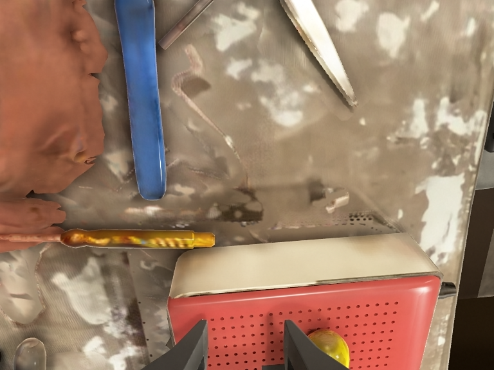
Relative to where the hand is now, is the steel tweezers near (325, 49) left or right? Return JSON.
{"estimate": "right"}
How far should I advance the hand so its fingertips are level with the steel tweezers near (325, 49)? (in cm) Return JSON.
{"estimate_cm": 5.9}
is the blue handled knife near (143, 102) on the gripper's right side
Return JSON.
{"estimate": false}
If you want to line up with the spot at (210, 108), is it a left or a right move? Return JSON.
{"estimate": "left"}
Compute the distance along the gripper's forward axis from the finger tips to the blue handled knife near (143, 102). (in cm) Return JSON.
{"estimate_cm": 5.5}
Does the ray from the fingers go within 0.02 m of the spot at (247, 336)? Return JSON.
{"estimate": false}
